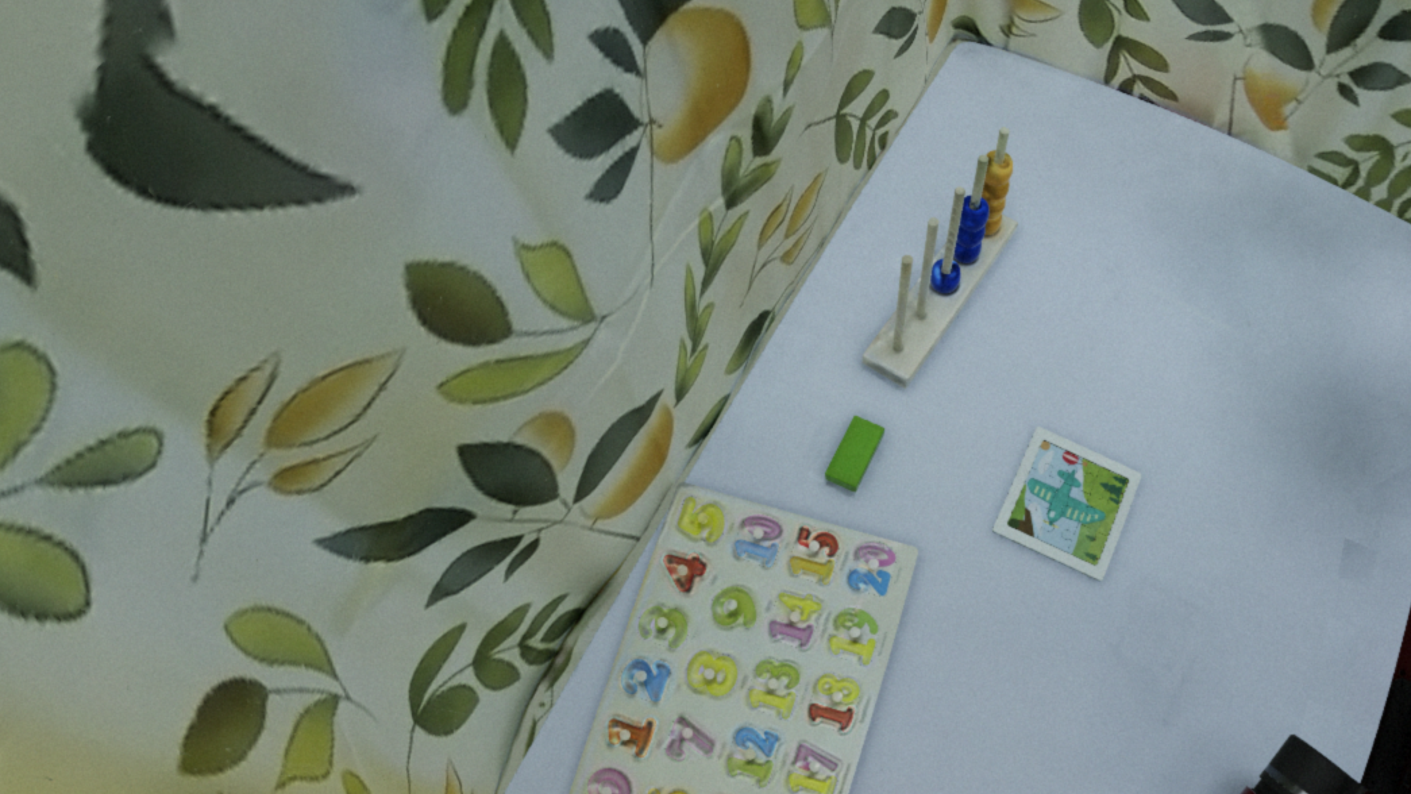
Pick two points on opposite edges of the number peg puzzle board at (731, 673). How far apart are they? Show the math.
Physical size ≈ 21.3 cm
Edge pixels: (622, 639), (870, 718)
Apparent size = √((870 - 622)² + (718 - 639)²) = 260 px
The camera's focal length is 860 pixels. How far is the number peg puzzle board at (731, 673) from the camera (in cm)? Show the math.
Distance = focal length · physical size / apparent size = 860 · 21.3 / 260 = 70.5 cm
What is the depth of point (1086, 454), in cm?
72.8
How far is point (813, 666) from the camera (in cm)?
67.3
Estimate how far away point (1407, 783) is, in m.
0.88
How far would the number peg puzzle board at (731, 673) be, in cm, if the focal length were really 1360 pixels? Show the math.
Distance = focal length · physical size / apparent size = 1360 · 21.3 / 260 = 111.4 cm
